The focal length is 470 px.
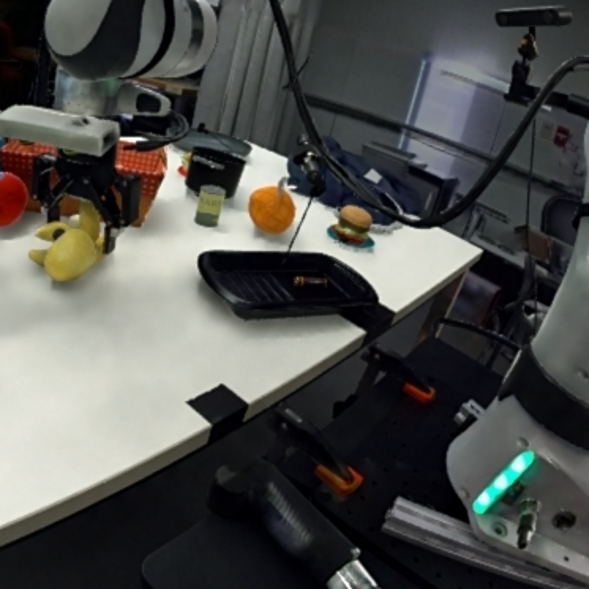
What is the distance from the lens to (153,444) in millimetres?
358

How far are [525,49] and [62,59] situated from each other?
0.68 meters

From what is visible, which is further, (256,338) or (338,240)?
(338,240)

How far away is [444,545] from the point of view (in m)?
0.37

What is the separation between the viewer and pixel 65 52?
0.989 feet

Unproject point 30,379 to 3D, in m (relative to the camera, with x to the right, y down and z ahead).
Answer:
(-0.230, 0.080, 0.366)

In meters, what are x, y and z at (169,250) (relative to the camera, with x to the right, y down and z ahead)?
(-0.182, -0.064, 0.670)

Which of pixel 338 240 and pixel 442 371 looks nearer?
pixel 442 371

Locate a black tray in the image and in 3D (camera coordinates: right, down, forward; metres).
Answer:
(253, 280), at (-0.057, -0.020, 0.657)

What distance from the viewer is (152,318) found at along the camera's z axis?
51.0cm

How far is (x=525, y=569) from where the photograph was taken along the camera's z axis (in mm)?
349

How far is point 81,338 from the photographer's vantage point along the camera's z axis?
439 mm

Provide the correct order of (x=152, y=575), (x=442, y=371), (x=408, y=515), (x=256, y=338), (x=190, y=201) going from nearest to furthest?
(x=152, y=575)
(x=408, y=515)
(x=256, y=338)
(x=442, y=371)
(x=190, y=201)

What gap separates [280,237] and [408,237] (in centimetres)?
37.2

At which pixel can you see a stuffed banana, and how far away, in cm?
(81, 237), 51.3 cm

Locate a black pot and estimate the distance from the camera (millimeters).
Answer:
[202,158], 836 millimeters

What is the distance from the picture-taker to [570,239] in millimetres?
1701

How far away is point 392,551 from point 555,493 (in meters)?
0.15

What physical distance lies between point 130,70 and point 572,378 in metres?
0.44

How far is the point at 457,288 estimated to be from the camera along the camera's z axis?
1131 mm
